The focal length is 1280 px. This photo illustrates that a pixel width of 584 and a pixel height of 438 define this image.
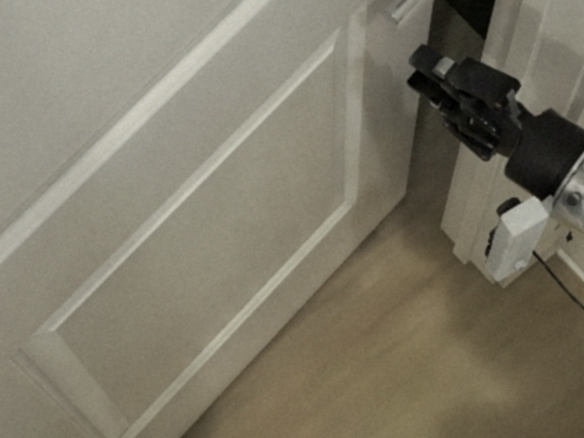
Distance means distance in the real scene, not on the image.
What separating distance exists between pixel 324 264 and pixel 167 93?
935mm

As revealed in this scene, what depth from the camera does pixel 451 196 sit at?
6.386ft

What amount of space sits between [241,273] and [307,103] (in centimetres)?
32.9

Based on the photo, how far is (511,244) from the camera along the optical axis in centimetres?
107.4

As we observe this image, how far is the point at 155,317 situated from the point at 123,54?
0.568m

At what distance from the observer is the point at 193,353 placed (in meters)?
1.728

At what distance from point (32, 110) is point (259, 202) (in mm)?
608

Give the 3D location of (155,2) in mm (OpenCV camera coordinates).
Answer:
(-101, -161, 944)

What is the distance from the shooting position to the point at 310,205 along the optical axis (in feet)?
5.541

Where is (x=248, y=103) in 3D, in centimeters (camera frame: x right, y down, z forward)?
(-4.2, -11.1, 123.2)

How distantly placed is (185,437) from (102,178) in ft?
3.266

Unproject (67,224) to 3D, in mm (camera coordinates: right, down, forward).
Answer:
(-190, 5, 1084)

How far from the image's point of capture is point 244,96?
1.210 metres

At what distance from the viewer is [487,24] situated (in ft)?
7.065

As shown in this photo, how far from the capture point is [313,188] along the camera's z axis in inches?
64.72

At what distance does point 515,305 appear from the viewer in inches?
80.78

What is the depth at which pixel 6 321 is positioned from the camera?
1123mm
